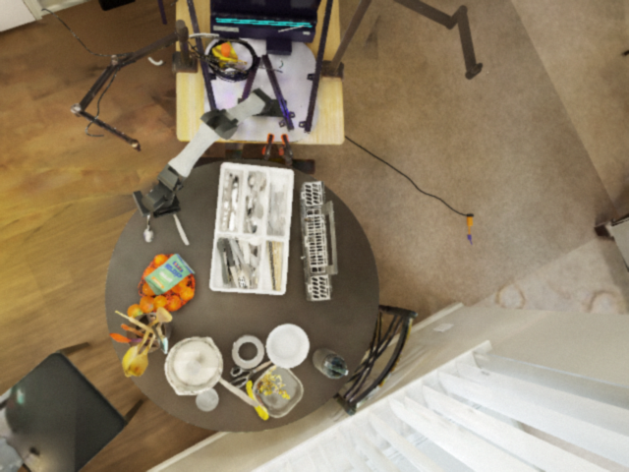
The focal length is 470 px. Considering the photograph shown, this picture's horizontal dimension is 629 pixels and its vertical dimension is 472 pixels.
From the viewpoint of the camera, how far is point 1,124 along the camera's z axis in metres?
2.447

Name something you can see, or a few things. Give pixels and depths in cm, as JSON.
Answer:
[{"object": "white cutlery tray", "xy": [280, 176], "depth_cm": 192.2}, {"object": "chair", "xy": [44, 403], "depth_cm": 191.7}, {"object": "clear food container", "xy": [279, 383], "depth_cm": 181.0}, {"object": "grey duct tape roll", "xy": [254, 362], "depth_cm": 177.0}]

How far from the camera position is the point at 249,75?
190.8 centimetres

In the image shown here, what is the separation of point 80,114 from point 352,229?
3.525 ft

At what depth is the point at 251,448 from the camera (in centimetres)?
201.7

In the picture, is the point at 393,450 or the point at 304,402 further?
the point at 304,402

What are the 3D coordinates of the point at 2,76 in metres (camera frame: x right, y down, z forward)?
(-1.642, -0.841, 2.476)

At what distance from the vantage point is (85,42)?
2573mm

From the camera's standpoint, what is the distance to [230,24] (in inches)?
73.27

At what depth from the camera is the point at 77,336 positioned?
238.9cm

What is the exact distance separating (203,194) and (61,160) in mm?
1110

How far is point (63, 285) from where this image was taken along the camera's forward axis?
7.894ft

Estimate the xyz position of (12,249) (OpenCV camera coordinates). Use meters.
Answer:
(-1.532, 0.067, 2.385)

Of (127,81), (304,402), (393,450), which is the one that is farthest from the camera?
(127,81)

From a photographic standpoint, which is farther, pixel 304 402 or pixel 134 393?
pixel 134 393

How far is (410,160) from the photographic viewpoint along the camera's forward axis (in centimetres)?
282.6

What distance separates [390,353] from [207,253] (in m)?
1.151

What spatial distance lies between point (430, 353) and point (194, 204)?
1.237 meters
